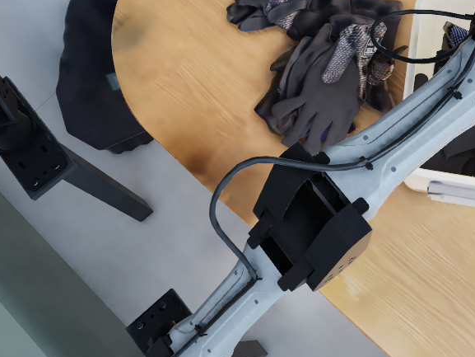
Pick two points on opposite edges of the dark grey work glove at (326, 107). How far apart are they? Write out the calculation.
Physical size ≈ 9.5 cm
Endpoints: (303, 85), (348, 128)
Size in pixels = √((348 − 303)² + (128 − 85)²) = 62 px
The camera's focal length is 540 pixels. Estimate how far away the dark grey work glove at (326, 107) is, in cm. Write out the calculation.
Distance = focal length × physical size ÷ size in pixels = 540 × 9.5 ÷ 62 = 82.7 cm
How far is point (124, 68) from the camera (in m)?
0.892
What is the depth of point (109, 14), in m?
1.401
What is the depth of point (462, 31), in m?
0.705
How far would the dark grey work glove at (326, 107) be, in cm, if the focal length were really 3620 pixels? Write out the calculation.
Distance = focal length × physical size ÷ size in pixels = 3620 × 9.5 ÷ 62 = 554.7 cm
